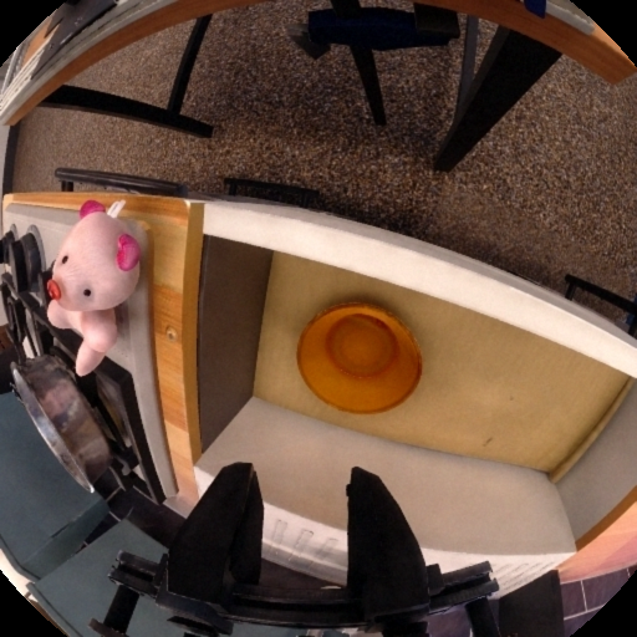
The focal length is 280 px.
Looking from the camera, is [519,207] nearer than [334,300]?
No

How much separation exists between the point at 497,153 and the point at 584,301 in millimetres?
413

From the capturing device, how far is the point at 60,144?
773mm

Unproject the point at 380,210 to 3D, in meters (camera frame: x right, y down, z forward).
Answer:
(0.132, -0.230, 0.558)

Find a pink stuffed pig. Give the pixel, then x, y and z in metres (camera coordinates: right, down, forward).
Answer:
(107, 261), at (-0.071, -0.019, 0.074)

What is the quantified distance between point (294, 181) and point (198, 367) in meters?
0.56

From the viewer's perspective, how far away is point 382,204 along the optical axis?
552 millimetres

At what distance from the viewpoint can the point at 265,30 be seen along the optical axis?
17.74 inches

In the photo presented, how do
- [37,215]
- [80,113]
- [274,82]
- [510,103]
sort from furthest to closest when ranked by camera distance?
[80,113] > [274,82] > [510,103] > [37,215]

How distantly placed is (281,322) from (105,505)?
249 mm

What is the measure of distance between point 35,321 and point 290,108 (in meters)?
0.65

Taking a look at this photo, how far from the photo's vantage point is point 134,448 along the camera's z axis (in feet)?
0.45

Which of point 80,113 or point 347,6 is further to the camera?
point 80,113

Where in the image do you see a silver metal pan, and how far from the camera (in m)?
(70, 444), 0.094 m

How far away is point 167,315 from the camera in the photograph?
11.6cm

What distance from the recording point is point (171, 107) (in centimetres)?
43.9

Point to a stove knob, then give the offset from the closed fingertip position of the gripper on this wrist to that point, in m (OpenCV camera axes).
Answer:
(20, 264), offset (-0.211, -0.095, 0.036)

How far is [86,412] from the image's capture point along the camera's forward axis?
11.0 cm

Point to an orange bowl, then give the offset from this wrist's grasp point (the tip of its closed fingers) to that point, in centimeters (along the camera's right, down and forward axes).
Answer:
(355,368), offset (3.1, -1.9, 11.9)

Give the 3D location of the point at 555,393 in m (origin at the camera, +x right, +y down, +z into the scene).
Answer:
(0.190, 0.060, 0.162)

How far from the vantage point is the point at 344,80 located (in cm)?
47.0
